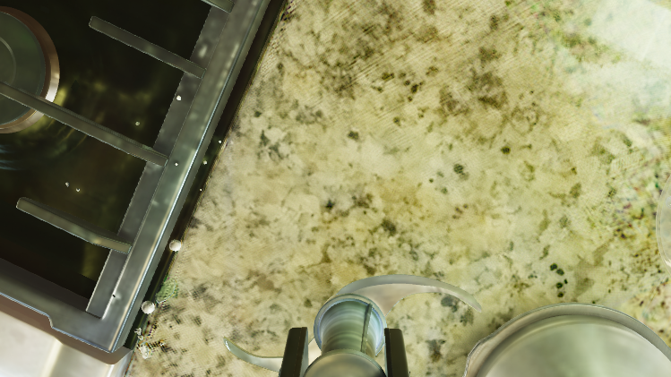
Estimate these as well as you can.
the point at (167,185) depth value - 0.312 metres
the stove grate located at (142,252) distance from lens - 0.318 metres
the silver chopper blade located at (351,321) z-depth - 0.185 metres
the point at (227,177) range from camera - 0.332 metres
